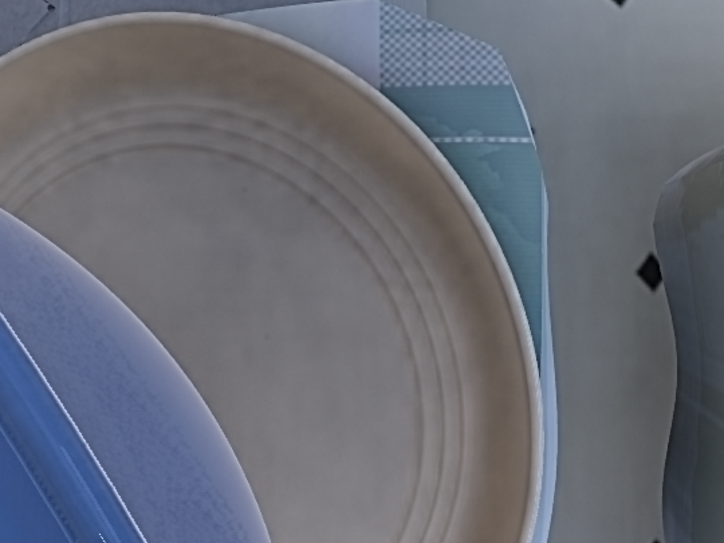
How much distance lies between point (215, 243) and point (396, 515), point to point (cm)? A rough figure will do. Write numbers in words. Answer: eight centimetres
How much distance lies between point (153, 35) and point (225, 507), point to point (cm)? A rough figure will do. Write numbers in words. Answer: thirteen centimetres
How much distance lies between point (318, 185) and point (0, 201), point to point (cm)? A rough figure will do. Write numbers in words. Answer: nine centimetres
